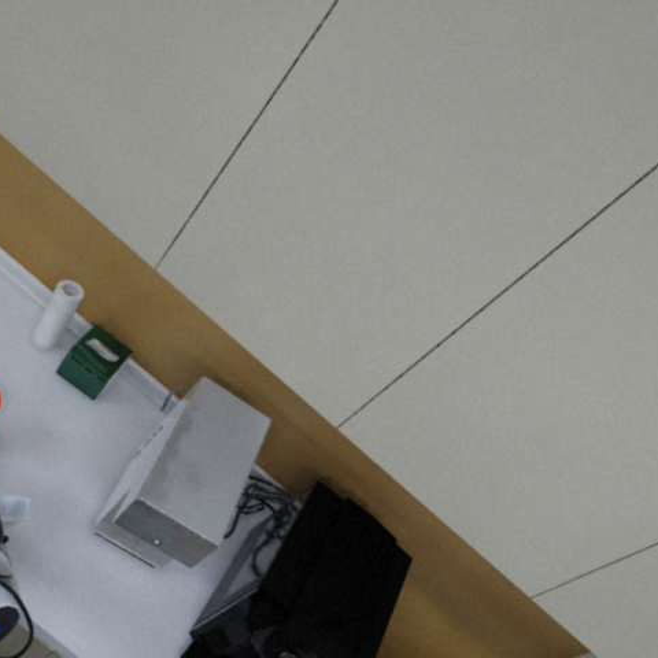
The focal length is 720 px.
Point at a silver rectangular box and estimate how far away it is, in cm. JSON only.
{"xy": [152, 507], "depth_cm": 128.5}
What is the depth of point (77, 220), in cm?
167.1
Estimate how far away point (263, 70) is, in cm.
95.3
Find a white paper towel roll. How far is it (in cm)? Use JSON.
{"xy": [52, 322], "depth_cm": 169.5}
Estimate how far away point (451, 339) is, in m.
1.06
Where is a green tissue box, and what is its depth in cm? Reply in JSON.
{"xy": [82, 362], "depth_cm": 169.5}
